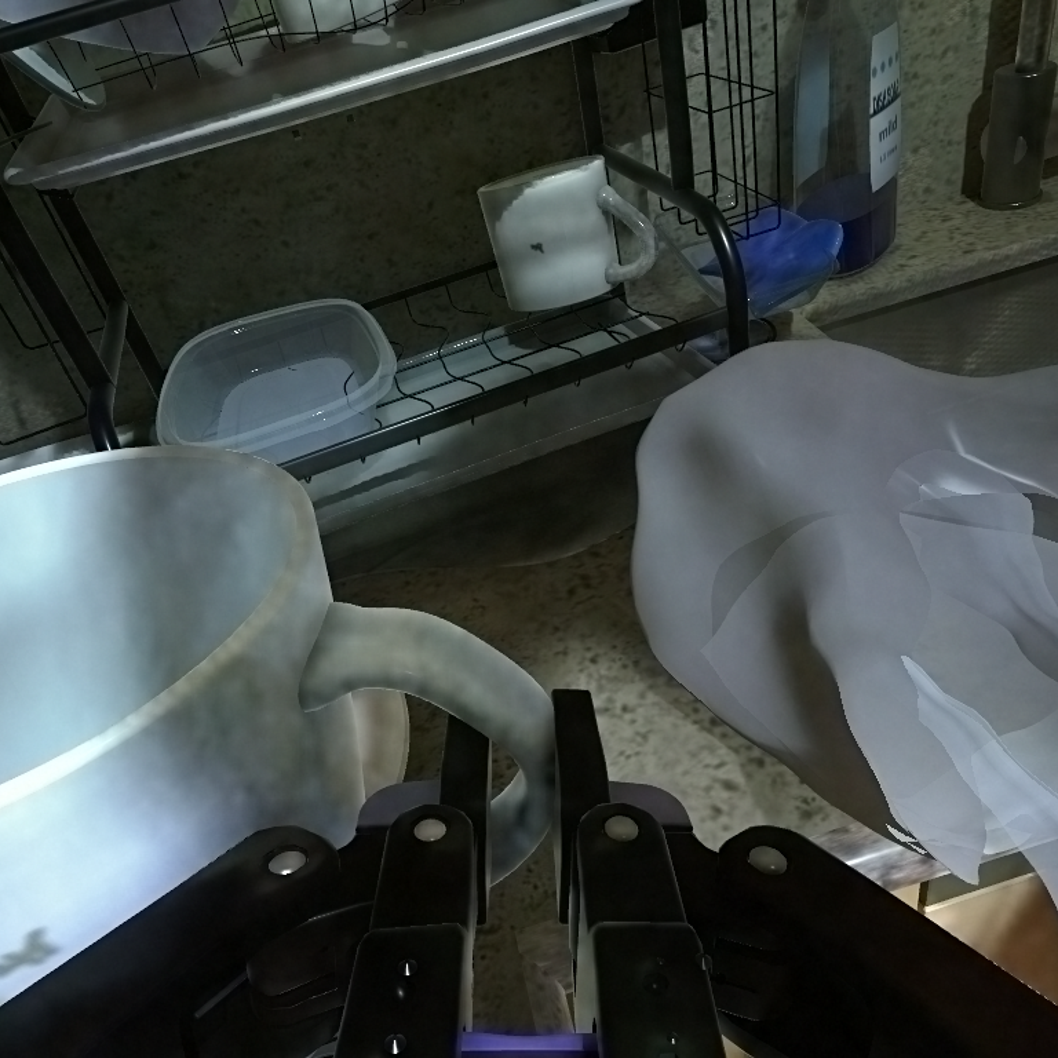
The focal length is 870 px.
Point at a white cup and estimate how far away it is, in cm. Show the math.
Location: (539, 221)
Opposite edges: (494, 253), (638, 211)
Span in pixels = √((638 - 494)² + (253 - 211)²) = 150 px
True span ≈ 11.3 cm
Distance from the camera = focal length · true span / span in pixels = 870 · 11.3 / 150 = 65.5 cm
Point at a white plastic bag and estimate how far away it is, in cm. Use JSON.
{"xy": [947, 690], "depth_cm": 40.6}
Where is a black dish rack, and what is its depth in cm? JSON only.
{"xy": [686, 236], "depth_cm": 76.2}
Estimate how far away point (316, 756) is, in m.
0.140
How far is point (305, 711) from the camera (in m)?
0.135
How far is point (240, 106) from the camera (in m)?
0.562
